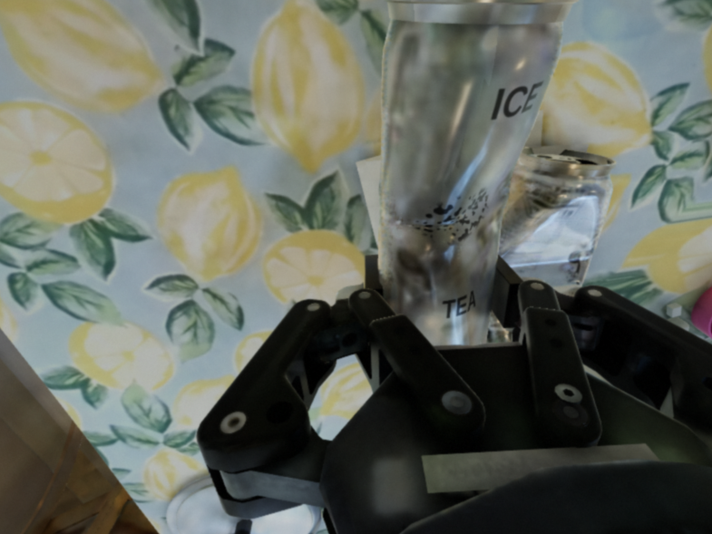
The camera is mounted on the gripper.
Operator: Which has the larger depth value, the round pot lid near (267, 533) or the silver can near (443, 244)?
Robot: The round pot lid
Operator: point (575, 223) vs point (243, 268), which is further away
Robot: Point (243, 268)
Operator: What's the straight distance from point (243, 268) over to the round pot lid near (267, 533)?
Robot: Roughly 32.2 centimeters
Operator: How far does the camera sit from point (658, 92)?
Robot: Roughly 20.2 centimeters
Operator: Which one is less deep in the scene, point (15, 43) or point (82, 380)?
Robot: Point (15, 43)
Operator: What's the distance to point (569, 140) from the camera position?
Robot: Roughly 21.5 centimeters
